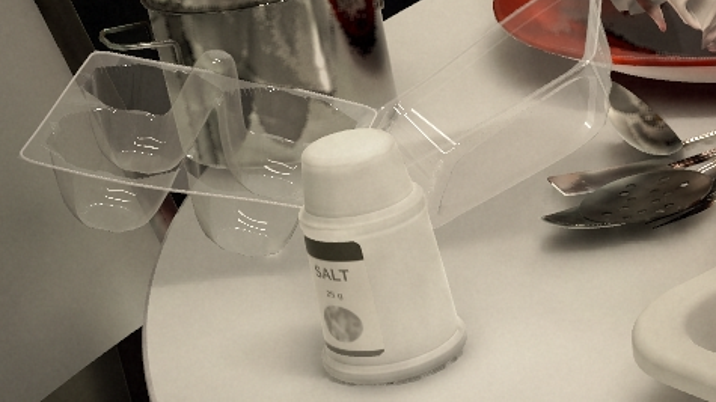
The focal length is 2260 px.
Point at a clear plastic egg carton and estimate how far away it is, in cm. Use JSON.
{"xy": [449, 128], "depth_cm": 86.1}
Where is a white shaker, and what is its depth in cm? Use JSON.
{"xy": [354, 256], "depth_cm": 67.6}
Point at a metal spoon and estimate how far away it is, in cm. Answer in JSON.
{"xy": [641, 130], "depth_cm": 81.1}
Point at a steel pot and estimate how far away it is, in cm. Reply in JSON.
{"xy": [281, 48], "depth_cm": 86.5}
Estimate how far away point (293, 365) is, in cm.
71.2
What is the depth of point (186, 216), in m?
0.85
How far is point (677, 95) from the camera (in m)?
0.89
